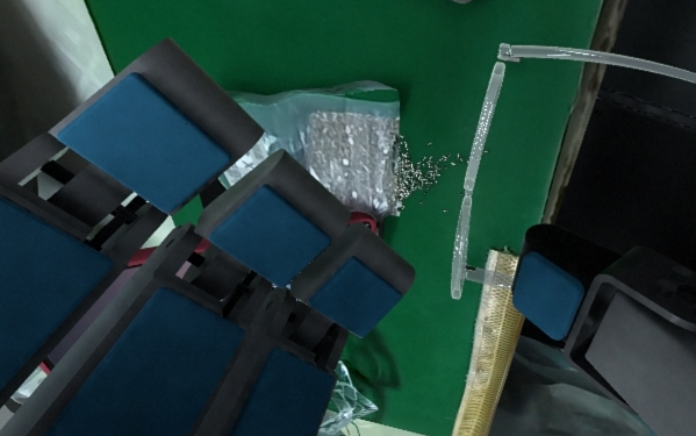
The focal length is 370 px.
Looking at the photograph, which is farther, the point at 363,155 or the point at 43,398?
the point at 363,155

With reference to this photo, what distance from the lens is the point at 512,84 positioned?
171 millimetres

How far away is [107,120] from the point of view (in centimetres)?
8.1

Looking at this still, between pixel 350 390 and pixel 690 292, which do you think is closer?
pixel 690 292

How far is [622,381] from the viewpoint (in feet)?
0.26

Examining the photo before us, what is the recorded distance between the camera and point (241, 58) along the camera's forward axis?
22.7cm

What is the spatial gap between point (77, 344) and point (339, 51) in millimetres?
163

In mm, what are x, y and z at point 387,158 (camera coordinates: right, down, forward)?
(29, -35, 222)

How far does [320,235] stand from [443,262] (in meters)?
0.17

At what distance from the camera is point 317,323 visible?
0.12 m

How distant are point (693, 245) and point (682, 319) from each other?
67.8 centimetres

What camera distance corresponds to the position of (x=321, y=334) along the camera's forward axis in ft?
0.40

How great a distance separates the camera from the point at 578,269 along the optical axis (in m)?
0.09

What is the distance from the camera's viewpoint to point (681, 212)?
1.593ft

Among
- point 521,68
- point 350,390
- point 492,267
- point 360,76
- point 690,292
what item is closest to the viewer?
point 690,292

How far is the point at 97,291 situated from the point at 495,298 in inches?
8.89

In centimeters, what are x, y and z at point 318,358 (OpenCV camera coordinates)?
(-0.6, 4.4, 12.1)
